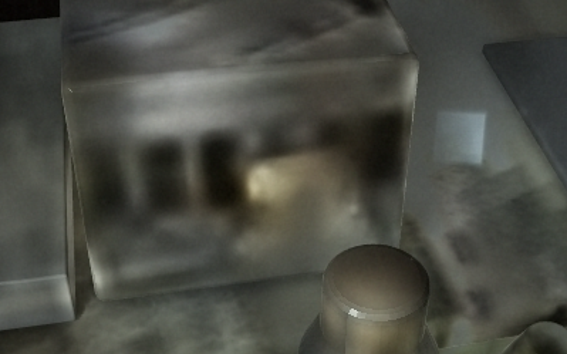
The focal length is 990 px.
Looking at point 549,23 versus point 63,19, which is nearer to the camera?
point 63,19

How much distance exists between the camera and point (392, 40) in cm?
54.6

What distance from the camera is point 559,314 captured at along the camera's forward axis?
0.621 meters

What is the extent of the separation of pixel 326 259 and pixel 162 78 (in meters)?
0.168

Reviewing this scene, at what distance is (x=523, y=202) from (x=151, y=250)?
0.263 meters

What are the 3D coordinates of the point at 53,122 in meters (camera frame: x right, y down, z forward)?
(-0.156, -0.037, 0.683)

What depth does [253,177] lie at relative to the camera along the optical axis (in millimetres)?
564

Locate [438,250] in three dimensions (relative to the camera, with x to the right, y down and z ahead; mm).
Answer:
(101, 48, 644)

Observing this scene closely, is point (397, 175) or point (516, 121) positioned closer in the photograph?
point (397, 175)

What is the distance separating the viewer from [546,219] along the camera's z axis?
0.667 metres

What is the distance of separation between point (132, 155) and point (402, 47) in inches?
6.21

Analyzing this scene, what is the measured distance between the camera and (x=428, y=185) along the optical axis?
695mm

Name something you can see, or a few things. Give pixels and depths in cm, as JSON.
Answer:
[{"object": "box", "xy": [257, 159], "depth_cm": 55.7}]

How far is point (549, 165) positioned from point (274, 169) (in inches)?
9.77

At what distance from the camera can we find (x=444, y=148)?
72.8 cm

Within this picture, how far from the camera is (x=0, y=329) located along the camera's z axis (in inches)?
23.18

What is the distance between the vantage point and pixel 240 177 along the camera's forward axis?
562 mm

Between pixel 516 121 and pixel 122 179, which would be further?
pixel 516 121
